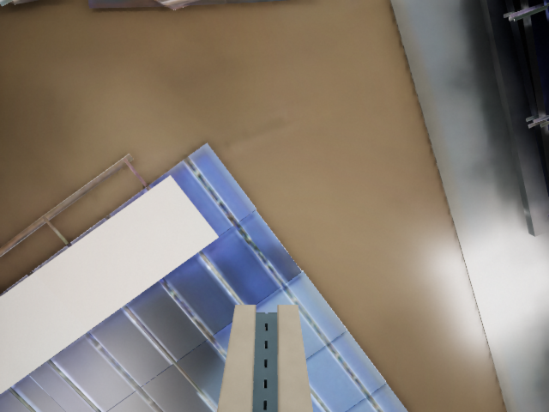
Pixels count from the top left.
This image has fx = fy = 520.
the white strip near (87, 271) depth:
19cm.
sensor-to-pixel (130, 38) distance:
18cm.
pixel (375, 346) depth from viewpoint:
22cm.
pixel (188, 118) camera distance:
19cm.
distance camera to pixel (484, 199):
21cm.
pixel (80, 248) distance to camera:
19cm.
